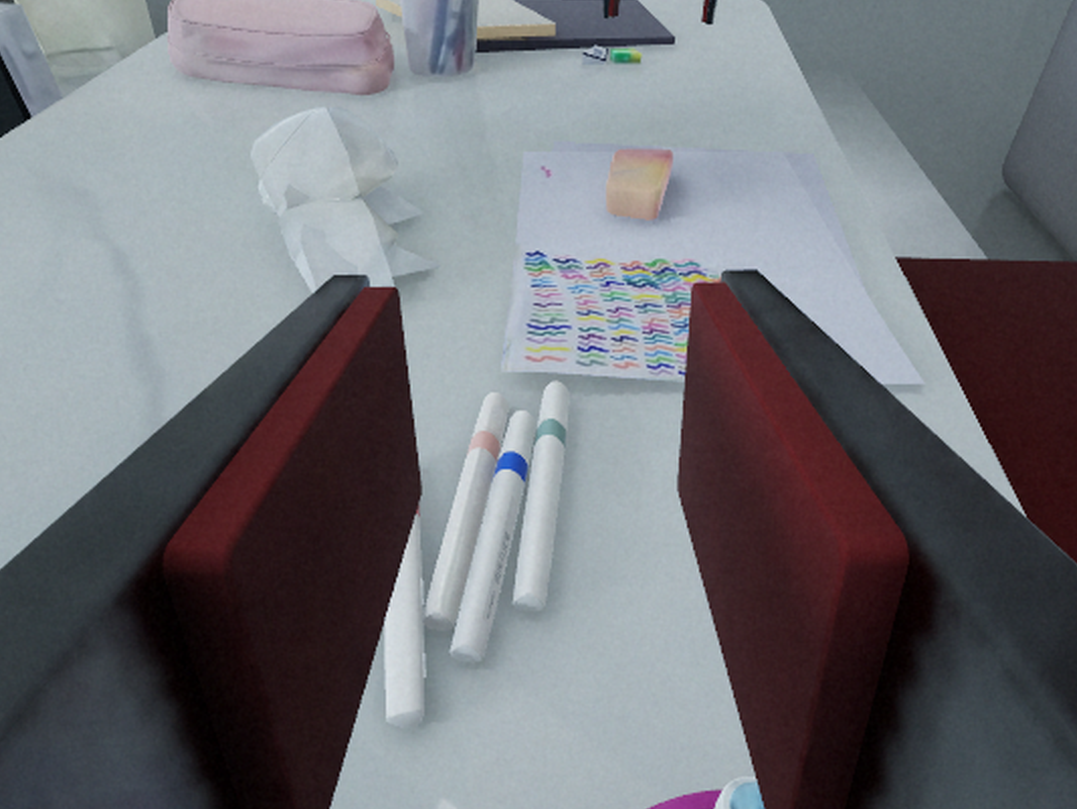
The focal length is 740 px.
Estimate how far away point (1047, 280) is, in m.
0.637
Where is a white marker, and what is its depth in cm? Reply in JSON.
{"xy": [461, 524], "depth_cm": 29.6}
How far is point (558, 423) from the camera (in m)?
0.342
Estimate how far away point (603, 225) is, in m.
0.506
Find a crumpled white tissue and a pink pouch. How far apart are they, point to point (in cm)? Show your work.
Crumpled white tissue: pixel (312, 166), depth ~ 45.5 cm
Pink pouch: pixel (318, 33), depth ~ 67.0 cm
Offset across the image ~ 20.8 cm
Depth offset = 67.0 - 45.5 = 21.5 cm
Distance = sqrt(offset across the image**2 + depth offset**2) = sqrt(20.8**2 + 21.5**2) = 29.9 cm
